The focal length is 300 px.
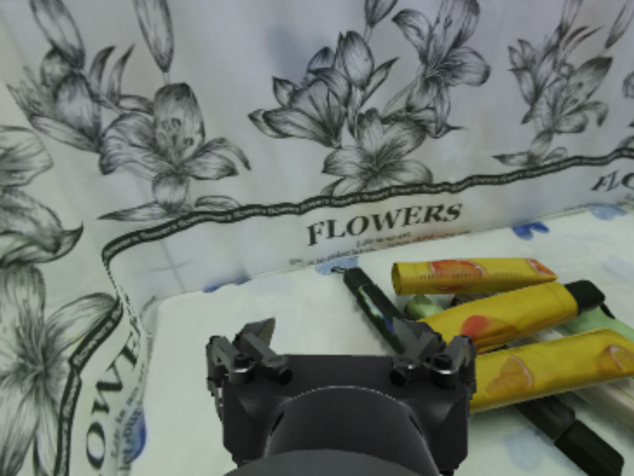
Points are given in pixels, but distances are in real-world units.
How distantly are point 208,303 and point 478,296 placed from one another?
16.68 inches

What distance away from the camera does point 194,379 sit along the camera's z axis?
1.320 ft

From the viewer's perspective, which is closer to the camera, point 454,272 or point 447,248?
point 454,272

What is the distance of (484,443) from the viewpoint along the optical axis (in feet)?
1.14

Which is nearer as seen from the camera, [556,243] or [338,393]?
[338,393]

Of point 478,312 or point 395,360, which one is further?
point 478,312

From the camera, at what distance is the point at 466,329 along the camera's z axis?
1.192ft

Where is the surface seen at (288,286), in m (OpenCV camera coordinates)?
(-0.052, 0.089, 0.532)

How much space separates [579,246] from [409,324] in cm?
61.5

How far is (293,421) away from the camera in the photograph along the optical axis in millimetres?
81

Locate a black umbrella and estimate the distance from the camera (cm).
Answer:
(589, 302), 39.7 cm

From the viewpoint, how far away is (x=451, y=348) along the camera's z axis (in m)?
0.13

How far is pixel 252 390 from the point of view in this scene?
110 mm

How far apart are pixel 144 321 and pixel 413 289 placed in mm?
421

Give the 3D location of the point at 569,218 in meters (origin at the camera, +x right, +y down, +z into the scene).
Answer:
(0.544, -0.038, 0.677)

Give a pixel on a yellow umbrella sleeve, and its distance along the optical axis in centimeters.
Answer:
(426, 281), 42.1 centimeters

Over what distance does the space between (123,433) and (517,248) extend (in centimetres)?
70.2

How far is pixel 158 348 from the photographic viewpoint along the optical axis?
43.9 cm

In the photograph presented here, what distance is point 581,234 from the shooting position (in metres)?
0.63
